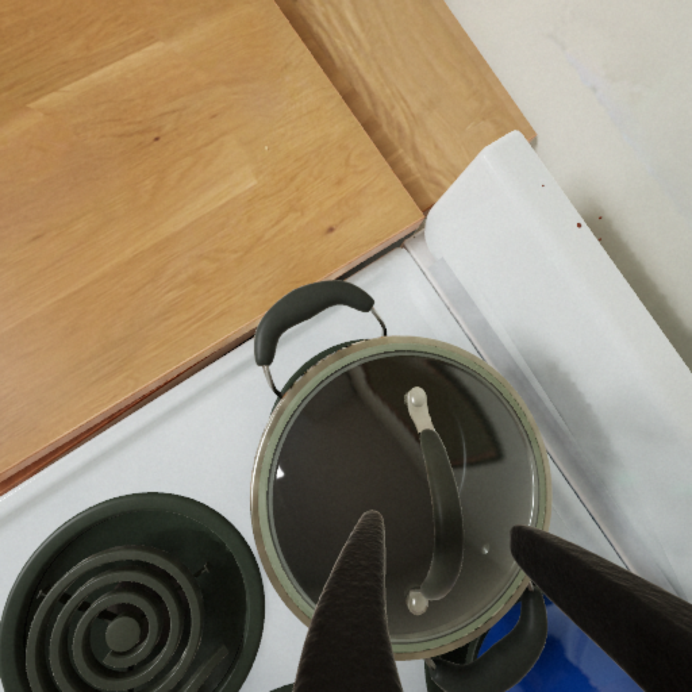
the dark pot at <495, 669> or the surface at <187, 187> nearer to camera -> The dark pot at <495, 669>.
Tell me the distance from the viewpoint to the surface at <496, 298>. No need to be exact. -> Approx. 0.29 m.
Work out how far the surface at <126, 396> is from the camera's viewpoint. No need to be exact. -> Approx. 0.27 m.
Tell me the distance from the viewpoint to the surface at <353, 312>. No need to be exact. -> Approx. 0.32 m.
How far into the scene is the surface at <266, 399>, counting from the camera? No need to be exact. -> Approx. 0.30 m.
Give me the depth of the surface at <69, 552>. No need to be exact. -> Approx. 0.27 m.
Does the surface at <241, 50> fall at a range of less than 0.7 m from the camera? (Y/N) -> Y.
